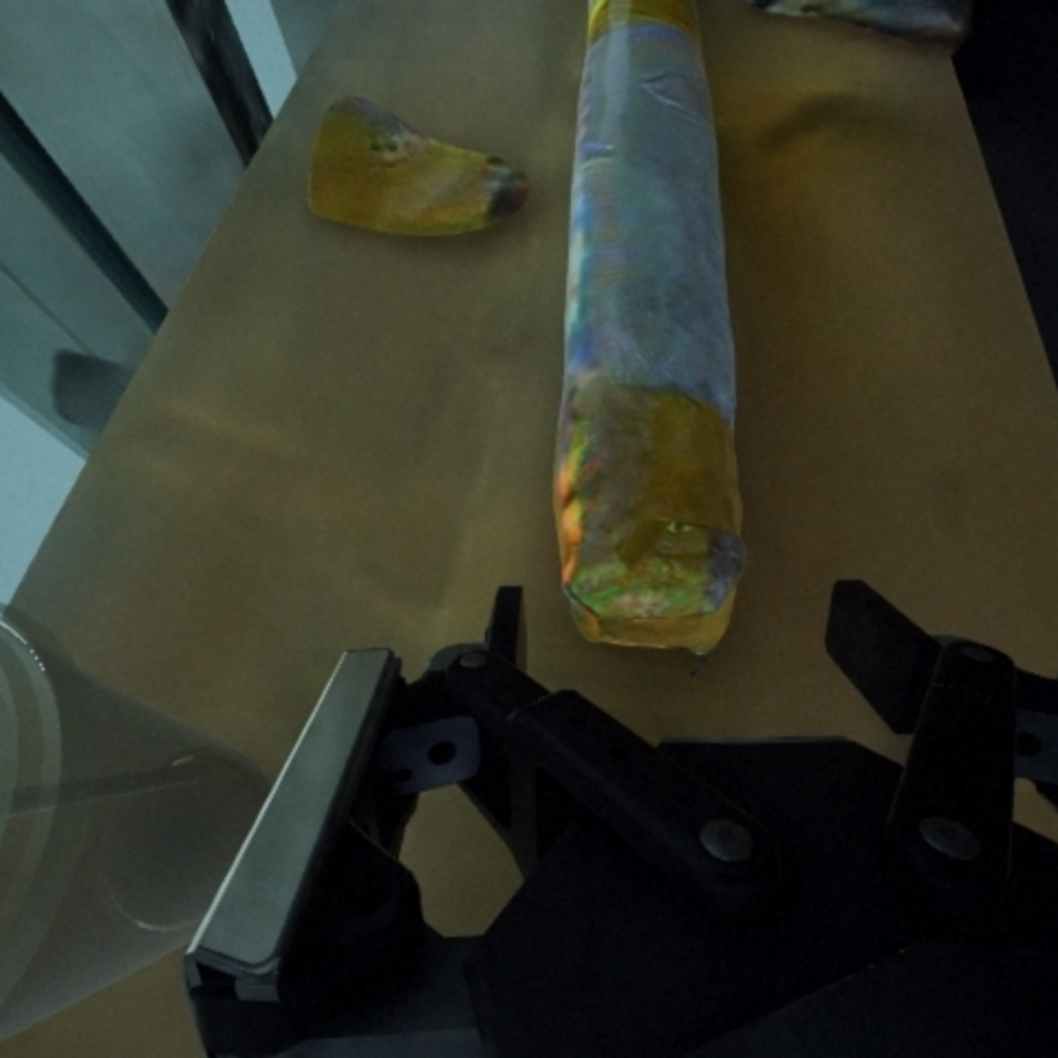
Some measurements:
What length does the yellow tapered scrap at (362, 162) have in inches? 4.4 in
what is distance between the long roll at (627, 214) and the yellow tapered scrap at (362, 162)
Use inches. 6.9 in
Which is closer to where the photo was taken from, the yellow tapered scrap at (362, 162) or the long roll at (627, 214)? The long roll
